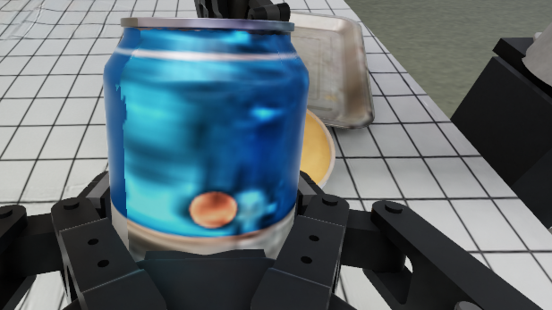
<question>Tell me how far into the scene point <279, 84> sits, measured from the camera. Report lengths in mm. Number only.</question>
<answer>84</answer>
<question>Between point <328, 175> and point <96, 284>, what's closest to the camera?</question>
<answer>point <96, 284></answer>
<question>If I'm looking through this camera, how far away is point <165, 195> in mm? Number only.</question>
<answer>84</answer>
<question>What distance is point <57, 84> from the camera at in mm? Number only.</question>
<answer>359</answer>
